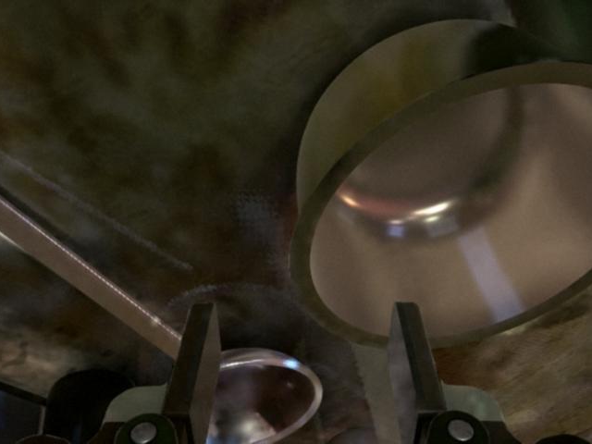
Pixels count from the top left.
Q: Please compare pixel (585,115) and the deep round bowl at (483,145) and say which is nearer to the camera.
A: pixel (585,115)
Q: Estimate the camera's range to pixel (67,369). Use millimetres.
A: 295 mm
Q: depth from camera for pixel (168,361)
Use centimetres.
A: 30.5 cm
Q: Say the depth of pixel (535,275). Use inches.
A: 8.7 in
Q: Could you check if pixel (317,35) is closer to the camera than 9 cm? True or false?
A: false
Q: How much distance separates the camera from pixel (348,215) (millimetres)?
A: 239 mm
